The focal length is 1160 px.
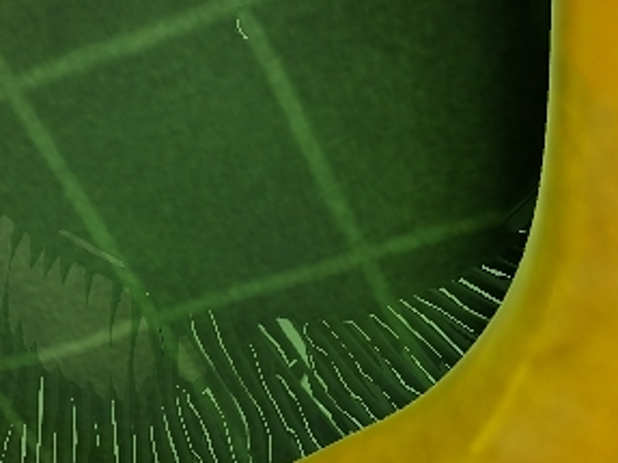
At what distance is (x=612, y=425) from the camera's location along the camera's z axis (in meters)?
0.147

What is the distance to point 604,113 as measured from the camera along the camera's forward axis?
0.126 m

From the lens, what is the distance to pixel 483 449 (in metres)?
0.159

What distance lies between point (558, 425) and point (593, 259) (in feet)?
0.083

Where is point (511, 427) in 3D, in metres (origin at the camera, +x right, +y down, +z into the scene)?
(0.027, 0.026, 0.154)

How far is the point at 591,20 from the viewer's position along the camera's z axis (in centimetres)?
12.2

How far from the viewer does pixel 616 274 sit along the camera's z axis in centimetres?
13.6

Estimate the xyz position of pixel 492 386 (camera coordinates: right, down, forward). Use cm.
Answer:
(2.5, 2.1, 15.8)

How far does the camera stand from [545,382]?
14.8cm

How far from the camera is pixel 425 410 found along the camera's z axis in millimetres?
177

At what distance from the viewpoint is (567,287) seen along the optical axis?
14.1 cm

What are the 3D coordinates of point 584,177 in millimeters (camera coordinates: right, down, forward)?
(31, -6, 132)

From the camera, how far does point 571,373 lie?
145mm
